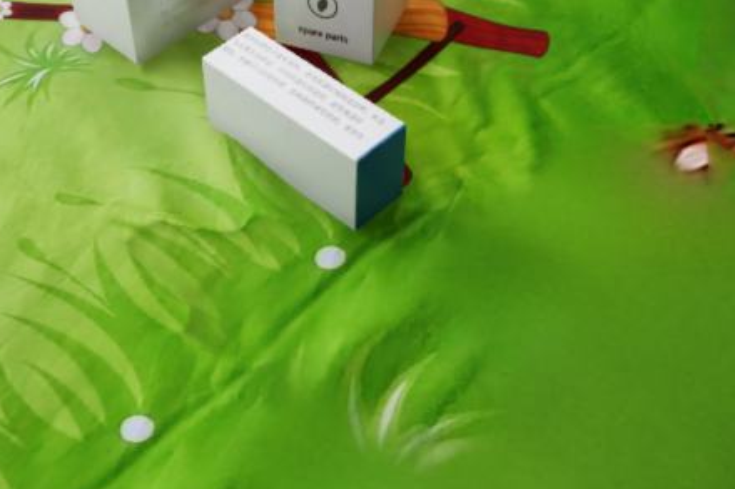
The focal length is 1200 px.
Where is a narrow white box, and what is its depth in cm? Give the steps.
Position in the image: (346, 136)
Opposite edges: (206, 55), (402, 193)
Span in the image = √((402 - 206)² + (193 - 55)²) = 240 px
Physical span ≈ 8.1 cm
Distance = focal length · physical span / span in the image = 1200 · 8.1 / 240 = 40.5 cm
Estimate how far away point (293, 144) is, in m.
0.392
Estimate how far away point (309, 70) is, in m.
0.397
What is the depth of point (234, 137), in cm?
42.0
